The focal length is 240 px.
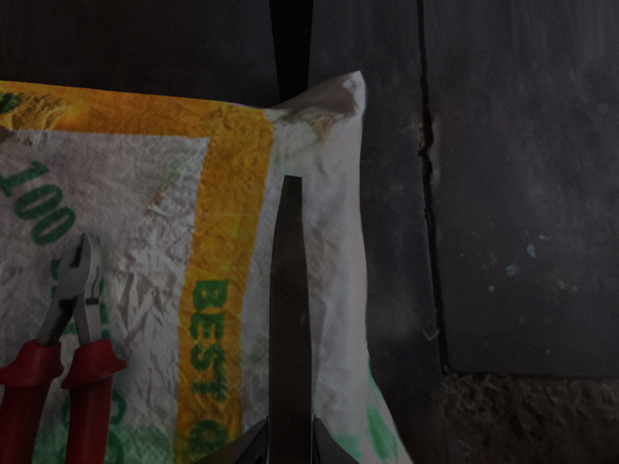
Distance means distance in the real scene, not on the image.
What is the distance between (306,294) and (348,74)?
173 mm

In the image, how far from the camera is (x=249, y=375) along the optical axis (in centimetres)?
15.3

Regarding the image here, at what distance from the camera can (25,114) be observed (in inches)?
6.78

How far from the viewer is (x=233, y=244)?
157 millimetres

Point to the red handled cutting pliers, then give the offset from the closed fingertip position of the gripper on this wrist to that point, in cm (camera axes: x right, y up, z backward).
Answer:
(77, 277), offset (-13.5, 8.7, -1.1)

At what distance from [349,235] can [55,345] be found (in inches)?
7.84

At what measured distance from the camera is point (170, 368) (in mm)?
153

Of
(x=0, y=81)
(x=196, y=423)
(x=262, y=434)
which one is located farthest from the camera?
(x=0, y=81)

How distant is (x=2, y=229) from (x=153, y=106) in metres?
0.14

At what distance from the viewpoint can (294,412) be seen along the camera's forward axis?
5.11 inches

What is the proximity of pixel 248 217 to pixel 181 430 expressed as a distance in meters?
0.14

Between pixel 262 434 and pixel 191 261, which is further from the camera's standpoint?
pixel 191 261

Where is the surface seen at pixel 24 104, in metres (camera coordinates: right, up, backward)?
(-0.212, 0.095, -0.175)

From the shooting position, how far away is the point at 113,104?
17.9 centimetres

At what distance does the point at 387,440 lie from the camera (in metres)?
0.15

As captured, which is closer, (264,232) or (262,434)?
(262,434)

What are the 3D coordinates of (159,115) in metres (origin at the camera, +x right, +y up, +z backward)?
(-0.112, 0.087, -0.175)

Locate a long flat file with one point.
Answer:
(291,414)

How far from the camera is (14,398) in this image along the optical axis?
0.437 ft
